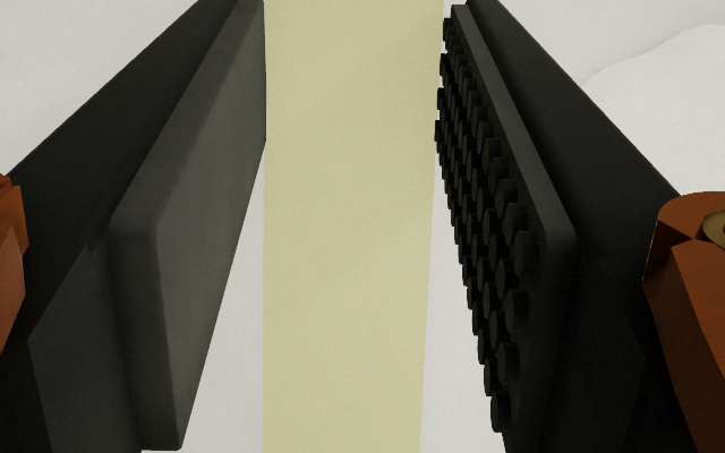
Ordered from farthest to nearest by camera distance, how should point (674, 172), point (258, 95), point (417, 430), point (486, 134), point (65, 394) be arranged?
point (674, 172) > point (417, 430) > point (258, 95) > point (486, 134) > point (65, 394)

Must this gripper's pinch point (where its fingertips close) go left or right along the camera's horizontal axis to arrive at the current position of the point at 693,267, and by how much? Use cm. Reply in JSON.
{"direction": "right", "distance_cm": 1.7}

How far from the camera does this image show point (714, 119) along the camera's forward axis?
14.8cm

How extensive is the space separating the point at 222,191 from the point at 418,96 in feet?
0.143

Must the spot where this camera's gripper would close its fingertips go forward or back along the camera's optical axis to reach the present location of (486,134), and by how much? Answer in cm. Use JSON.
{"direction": "back", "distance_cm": 3.8}

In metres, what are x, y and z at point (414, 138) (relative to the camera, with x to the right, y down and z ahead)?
(0.007, -0.013, 0.111)

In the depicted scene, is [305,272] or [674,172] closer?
[305,272]

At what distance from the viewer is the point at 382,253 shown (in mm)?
115

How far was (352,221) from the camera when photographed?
0.373 feet

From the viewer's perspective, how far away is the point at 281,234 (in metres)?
0.114

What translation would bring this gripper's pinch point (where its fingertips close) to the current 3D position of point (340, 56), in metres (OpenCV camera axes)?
(-0.002, -0.003, 0.001)

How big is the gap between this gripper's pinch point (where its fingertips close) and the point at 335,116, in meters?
0.006

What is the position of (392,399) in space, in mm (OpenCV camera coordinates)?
(5, 27, 120)

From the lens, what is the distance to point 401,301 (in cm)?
11.7

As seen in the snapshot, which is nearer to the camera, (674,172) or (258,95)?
(258,95)

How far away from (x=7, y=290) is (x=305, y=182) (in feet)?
0.252

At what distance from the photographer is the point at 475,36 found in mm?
90

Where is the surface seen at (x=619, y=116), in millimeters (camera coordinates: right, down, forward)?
(49, -21, 148)

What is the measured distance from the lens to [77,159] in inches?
2.18

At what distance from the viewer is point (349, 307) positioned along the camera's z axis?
11.7cm

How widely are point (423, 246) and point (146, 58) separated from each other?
0.053 meters

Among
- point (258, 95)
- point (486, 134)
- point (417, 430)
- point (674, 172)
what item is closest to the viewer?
point (486, 134)

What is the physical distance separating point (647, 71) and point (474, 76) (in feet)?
0.262

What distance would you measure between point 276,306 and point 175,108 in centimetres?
5.4

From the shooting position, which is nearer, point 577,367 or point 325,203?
point 577,367

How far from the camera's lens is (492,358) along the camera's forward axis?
64mm
